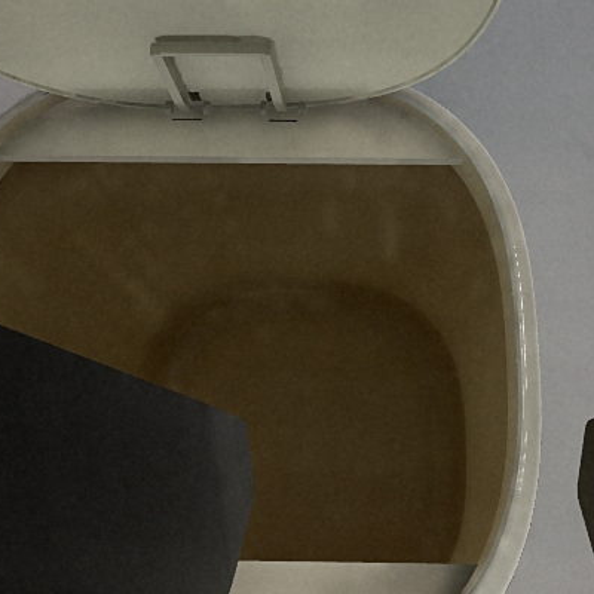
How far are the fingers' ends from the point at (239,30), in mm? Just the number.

101

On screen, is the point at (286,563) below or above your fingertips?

below

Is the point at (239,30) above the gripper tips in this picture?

yes

